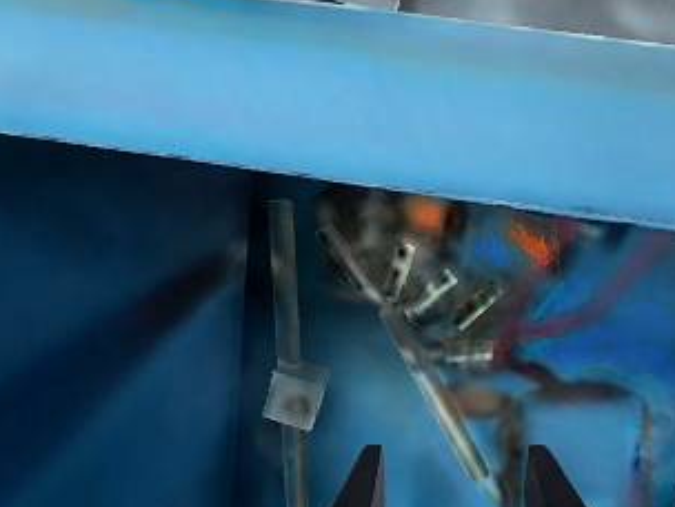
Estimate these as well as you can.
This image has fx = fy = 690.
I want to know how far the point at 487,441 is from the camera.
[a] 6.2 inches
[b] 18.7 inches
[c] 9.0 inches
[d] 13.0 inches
[a] 6.2 inches

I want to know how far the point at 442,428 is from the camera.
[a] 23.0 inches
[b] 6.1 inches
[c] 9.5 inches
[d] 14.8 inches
[b] 6.1 inches

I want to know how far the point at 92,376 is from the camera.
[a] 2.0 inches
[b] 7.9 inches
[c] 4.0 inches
[c] 4.0 inches

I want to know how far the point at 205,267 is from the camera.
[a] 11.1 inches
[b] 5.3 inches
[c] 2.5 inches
[b] 5.3 inches

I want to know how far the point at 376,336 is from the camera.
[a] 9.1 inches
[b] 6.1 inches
[b] 6.1 inches

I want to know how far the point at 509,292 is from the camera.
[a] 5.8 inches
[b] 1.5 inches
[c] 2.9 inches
[a] 5.8 inches

